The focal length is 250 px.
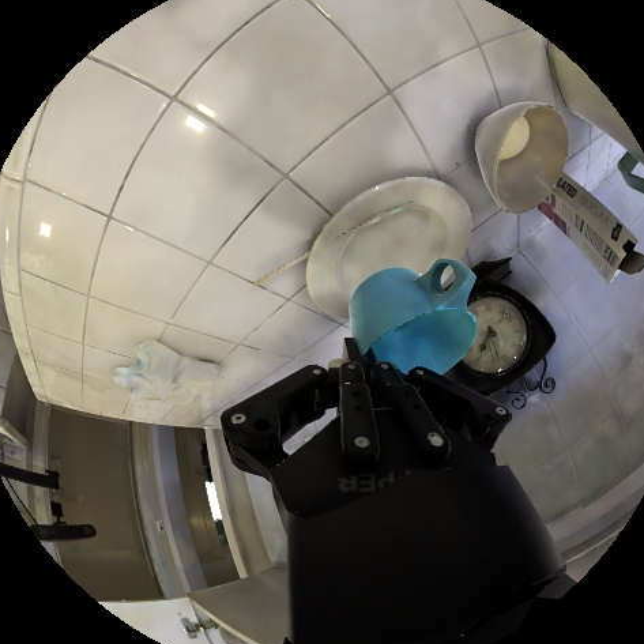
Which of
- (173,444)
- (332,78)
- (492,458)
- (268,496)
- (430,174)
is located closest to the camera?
(492,458)

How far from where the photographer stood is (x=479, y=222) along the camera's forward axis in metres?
0.272

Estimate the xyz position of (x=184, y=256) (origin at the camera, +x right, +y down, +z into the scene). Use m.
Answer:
(-0.132, -0.063, 0.208)

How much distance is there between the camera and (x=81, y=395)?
0.334m

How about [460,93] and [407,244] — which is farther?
[407,244]

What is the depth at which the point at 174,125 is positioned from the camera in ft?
0.372

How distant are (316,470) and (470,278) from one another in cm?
11.8

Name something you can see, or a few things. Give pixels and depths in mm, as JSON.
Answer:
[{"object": "crumpled cloth", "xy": [162, 362], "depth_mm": 320}, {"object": "small cardboard box", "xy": [569, 202], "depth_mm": 167}, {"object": "bowl", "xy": [539, 158], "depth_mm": 154}]

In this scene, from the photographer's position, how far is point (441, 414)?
0.110m

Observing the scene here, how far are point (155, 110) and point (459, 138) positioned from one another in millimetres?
259

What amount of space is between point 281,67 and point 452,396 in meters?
0.226

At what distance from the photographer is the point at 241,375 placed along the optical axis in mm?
433

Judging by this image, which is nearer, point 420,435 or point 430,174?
point 420,435

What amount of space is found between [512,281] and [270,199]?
1.354ft

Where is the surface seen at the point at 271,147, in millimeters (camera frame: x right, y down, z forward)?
(-39, -132, 153)

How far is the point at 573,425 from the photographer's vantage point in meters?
0.214

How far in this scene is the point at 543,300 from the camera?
300 millimetres

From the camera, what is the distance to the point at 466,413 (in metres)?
0.097
